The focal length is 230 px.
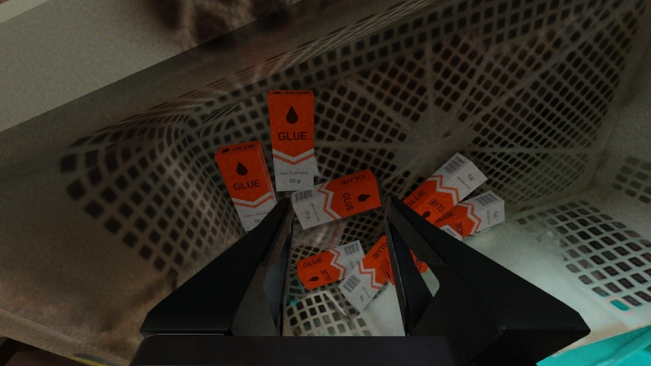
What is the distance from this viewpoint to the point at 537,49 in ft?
0.696

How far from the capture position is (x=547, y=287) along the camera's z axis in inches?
10.45

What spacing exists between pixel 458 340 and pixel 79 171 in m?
0.165

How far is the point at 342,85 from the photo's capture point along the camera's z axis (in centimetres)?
20.6

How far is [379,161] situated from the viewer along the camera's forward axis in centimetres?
25.3

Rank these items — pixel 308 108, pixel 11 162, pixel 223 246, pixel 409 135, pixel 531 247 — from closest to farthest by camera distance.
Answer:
pixel 11 162, pixel 308 108, pixel 223 246, pixel 409 135, pixel 531 247

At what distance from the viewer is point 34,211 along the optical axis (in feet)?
0.286

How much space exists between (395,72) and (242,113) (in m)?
0.143

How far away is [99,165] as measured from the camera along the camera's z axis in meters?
0.115

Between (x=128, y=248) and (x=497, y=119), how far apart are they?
0.330 m

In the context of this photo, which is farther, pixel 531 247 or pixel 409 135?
pixel 531 247

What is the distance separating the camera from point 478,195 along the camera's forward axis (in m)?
0.299

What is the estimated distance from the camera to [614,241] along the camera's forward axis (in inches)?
11.07

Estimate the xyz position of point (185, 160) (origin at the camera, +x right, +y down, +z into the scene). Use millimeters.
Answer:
(-123, -20, 199)

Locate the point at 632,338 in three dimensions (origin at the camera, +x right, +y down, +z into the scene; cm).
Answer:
(33.5, 16.9, 25.3)

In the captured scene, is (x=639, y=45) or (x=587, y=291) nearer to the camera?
(x=639, y=45)

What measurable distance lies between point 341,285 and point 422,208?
0.136 meters
